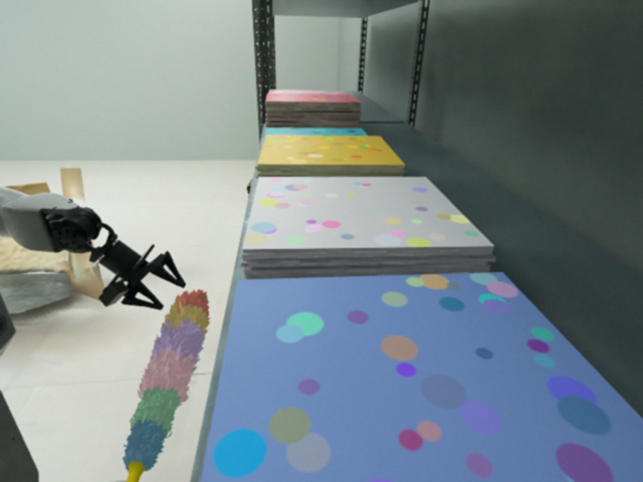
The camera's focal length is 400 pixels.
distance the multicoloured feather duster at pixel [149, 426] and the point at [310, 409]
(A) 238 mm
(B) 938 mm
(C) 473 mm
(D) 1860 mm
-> C
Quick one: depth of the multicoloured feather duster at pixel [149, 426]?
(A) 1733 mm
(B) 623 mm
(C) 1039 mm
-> B
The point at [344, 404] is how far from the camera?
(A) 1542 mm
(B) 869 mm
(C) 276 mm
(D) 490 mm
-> C
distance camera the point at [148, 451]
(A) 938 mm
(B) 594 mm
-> B
